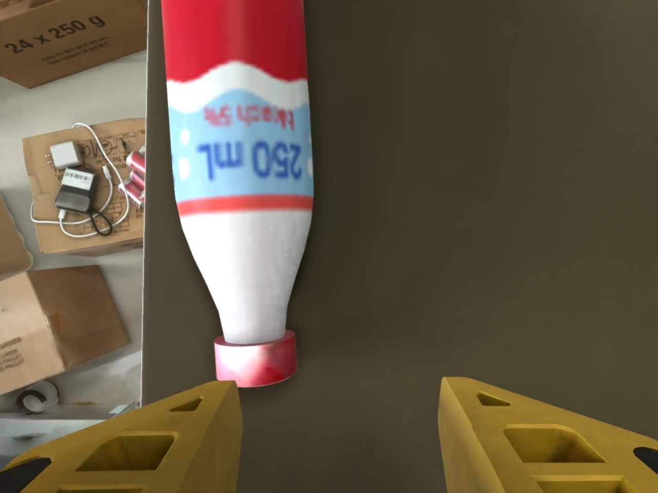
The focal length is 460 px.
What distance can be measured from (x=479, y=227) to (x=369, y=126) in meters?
0.06

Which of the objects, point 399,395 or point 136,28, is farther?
point 136,28

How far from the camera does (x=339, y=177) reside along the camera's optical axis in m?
0.17

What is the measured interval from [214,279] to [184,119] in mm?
48

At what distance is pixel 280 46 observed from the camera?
135mm

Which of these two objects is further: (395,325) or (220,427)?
(395,325)

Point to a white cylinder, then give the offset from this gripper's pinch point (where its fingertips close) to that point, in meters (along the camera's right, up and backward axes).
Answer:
[33,395], offset (-0.716, -0.330, -1.006)

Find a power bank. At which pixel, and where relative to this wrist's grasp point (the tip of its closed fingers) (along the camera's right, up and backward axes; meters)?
[85, 186], offset (-0.484, 0.148, -0.808)

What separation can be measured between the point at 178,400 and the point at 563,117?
0.16 metres

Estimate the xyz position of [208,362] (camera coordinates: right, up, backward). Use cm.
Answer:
(-4.5, -4.4, -17.1)

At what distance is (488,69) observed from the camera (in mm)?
168

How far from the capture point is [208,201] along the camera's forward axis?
0.431 feet

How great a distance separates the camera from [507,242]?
0.554 feet

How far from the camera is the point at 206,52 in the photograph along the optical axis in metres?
0.13

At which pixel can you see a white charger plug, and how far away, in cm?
(60, 158), 89.7 cm

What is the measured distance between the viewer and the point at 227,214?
13.1cm

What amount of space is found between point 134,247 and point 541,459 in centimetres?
107.1

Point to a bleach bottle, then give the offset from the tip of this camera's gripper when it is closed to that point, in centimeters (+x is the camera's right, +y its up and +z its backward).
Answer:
(232, 242), offset (-3.0, 3.1, -4.0)

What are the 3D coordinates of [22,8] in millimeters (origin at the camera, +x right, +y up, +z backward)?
(-588, 458, -875)

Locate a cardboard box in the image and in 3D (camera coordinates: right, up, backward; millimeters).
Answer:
[51, 318], at (-553, -144, -908)

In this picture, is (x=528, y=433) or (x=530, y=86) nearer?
(x=528, y=433)

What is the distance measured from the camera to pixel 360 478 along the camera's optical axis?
17.1 cm
